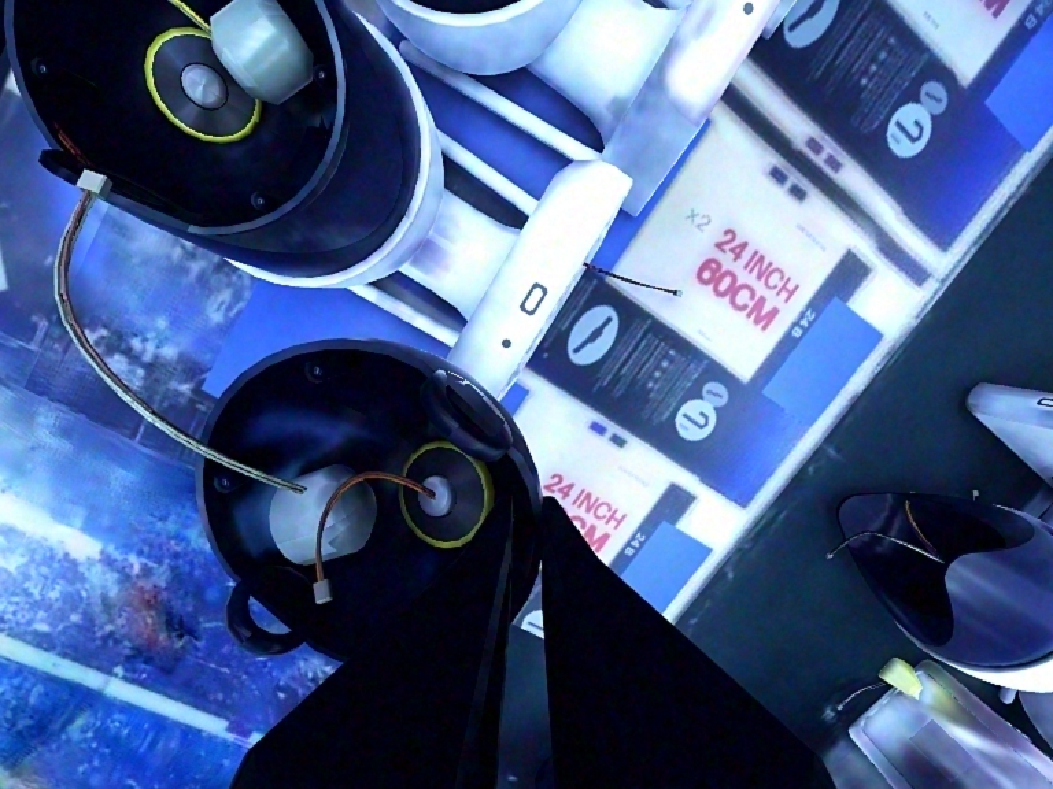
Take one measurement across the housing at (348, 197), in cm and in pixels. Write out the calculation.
Actual size ≈ 9.9 cm
Opposite edges: (301, 287), (412, 76)
Apparent size = √((412 − 301)² + (287 − 76)²) = 238 px
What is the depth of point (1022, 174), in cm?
30.4
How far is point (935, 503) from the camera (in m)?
0.32
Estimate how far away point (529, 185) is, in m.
0.28
